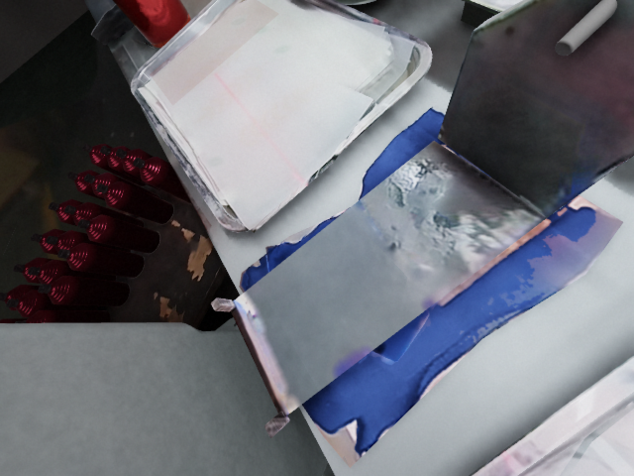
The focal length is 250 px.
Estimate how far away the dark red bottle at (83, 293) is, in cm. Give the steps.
True size ≈ 7.9 cm
Edge pixels: (83, 305), (84, 277)
Size in pixels = √((84 - 83)² + (305 - 277)²) = 28 px
Depth = focal length · true size / size in pixels = 250 · 7.9 / 28 = 70.5 cm
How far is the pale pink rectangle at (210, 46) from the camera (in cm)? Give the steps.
True size ≈ 17.2 cm
Edge pixels: (161, 90), (262, 2)
Size in pixels = √((262 - 161)² + (90 - 2)²) = 134 px
Depth = focal length · true size / size in pixels = 250 · 17.2 / 134 = 32.1 cm
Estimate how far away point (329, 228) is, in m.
0.205
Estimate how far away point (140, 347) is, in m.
0.163
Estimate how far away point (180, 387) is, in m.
0.169
